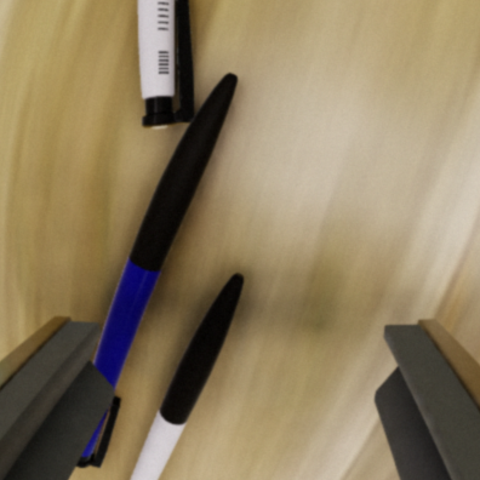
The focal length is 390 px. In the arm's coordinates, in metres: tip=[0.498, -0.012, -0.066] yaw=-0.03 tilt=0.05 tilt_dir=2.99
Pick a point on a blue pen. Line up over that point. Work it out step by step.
Blue pen: pixel (125, 324)
Where the gripper would land: (251, 309)
Error right in the image ≈ -0.034 m
Error up in the image ≈ -0.002 m
Image right, in the arm's axes = (cos(yaw), sin(yaw)) = (cos(-0.03), sin(-0.03)) = (1.000, -0.030)
Image up, in the arm's axes = (-sin(yaw), cos(yaw)) = (0.030, 1.000)
Move = error right × image right + error up × image up = -0.034 × (1.000, -0.030) + (-0.002) × (0.030, 1.000) = (-0.034, -0.001) m
Goal = tip + move = (0.498, -0.012) + (-0.034, -0.001) = (0.464, -0.013) m
Distance to move = √((-0.034)² + (-0.001)²) = 0.034 m
Lined up before the move (within 0.02 m)? 0.034 ≥ 0.02, so no
